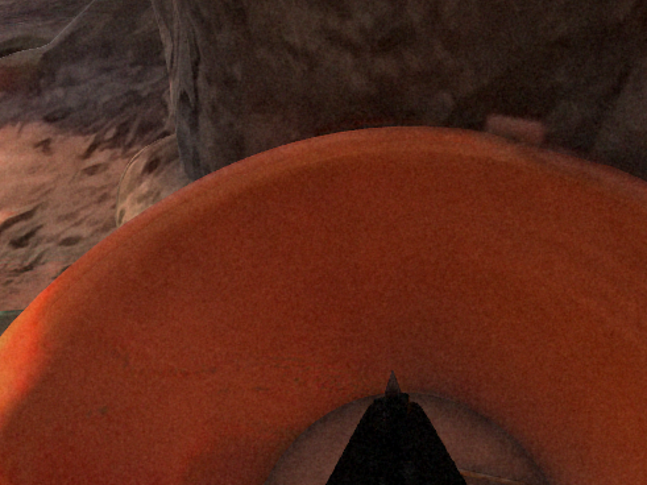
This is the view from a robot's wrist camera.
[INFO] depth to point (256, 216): 20 cm.
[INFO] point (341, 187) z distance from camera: 20 cm.
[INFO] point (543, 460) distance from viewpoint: 25 cm.
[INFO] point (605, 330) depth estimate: 19 cm.
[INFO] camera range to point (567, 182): 17 cm.
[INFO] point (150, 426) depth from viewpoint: 20 cm.
